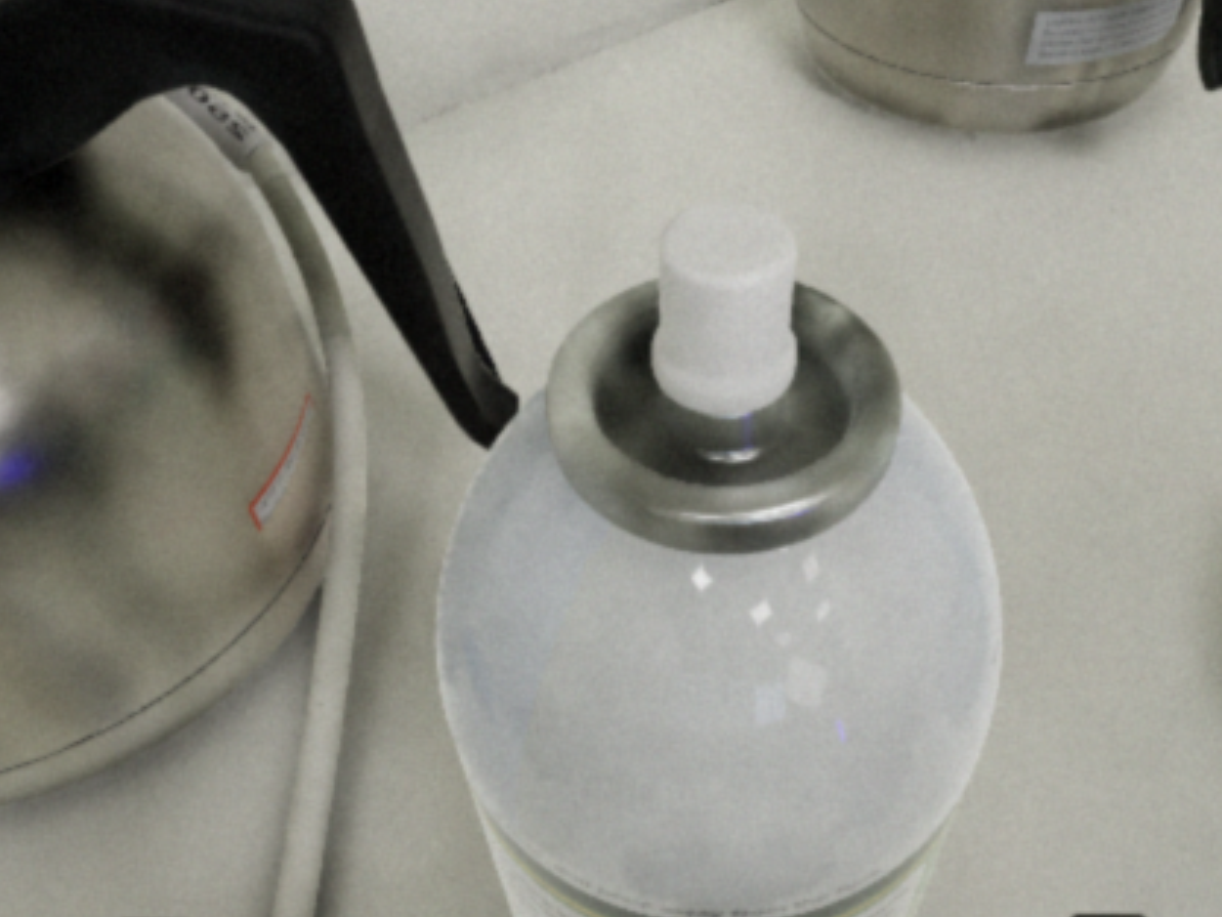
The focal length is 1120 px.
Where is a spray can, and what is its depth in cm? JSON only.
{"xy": [628, 692], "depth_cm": 9.8}
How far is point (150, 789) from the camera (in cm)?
26.6
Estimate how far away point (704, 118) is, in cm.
46.1
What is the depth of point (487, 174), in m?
0.435
